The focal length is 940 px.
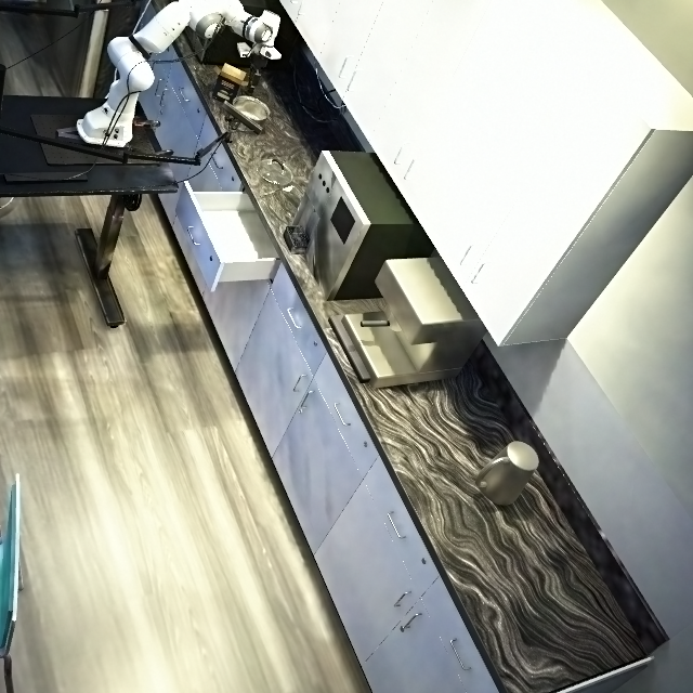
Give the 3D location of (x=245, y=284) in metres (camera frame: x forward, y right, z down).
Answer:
(4.154, -0.450, -0.277)

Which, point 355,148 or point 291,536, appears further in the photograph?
point 355,148

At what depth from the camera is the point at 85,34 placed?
5.02m

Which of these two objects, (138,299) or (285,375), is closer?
(285,375)

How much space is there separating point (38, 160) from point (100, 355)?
0.97 meters

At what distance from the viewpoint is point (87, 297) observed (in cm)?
444.6

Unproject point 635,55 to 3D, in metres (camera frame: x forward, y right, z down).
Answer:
(2.841, 0.877, -0.883)

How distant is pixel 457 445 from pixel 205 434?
1.27 metres

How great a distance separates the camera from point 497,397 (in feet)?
11.96

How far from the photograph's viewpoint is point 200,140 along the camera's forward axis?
4.43 meters

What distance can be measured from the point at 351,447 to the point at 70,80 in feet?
10.07

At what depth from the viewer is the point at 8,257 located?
443.7 cm

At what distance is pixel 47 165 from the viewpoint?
144.09 inches

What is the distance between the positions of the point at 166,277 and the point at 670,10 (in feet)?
9.04

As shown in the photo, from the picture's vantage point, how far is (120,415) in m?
4.07

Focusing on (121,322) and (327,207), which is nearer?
(327,207)

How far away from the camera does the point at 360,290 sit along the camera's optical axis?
3728mm
